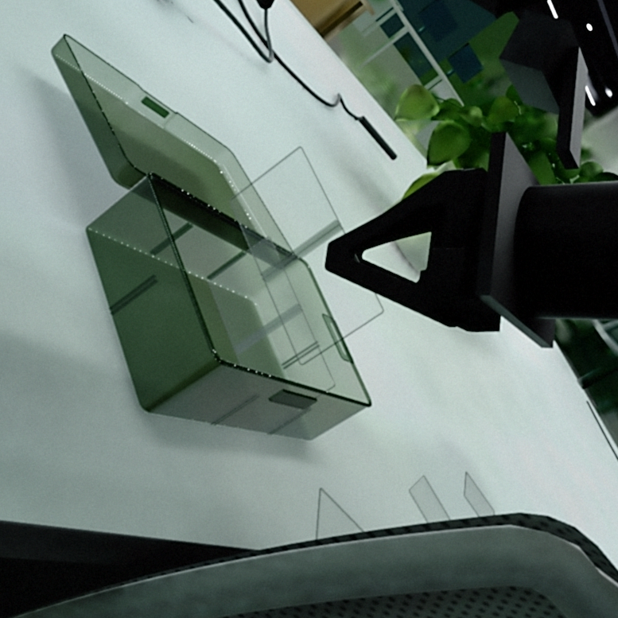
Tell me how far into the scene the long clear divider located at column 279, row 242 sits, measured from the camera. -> 392 millimetres
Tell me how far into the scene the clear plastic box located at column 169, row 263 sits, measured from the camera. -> 358 millimetres
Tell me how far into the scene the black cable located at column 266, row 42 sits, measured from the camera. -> 1066 millimetres
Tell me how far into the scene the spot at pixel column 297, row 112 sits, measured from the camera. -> 1004 millimetres
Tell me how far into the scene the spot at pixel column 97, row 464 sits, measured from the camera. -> 308 millimetres
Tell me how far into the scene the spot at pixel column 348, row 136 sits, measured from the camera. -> 1235 millimetres
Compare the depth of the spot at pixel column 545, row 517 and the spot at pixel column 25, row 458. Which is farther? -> the spot at pixel column 25, row 458
